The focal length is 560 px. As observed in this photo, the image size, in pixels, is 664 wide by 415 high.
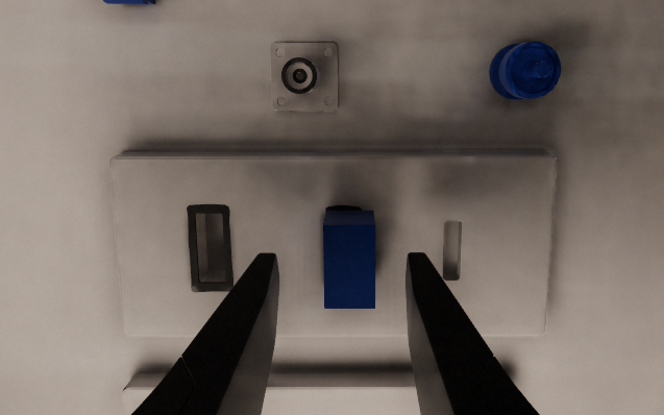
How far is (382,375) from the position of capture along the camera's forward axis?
163 millimetres

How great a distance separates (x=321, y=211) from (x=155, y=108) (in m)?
0.052

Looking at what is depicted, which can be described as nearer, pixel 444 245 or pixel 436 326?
pixel 436 326

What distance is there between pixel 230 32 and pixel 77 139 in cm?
5.1

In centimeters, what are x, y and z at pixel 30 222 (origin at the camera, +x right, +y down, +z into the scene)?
(-8.4, 0.4, 16.0)

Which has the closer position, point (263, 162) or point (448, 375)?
point (448, 375)

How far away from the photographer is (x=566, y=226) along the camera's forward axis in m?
0.154

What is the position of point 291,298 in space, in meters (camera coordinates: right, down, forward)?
(-0.011, 0.025, 0.153)

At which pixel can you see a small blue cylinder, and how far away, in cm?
(531, 68), 12.8 cm

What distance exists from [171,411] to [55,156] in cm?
9.3

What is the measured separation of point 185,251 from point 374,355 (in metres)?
0.062

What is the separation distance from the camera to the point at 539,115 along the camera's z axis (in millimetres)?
147

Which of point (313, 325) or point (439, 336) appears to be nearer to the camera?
point (439, 336)

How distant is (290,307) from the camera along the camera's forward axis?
0.153m

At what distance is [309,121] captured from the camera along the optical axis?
150 millimetres

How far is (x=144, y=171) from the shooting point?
147 millimetres

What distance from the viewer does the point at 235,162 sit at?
0.477ft

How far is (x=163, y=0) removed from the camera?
5.73 inches
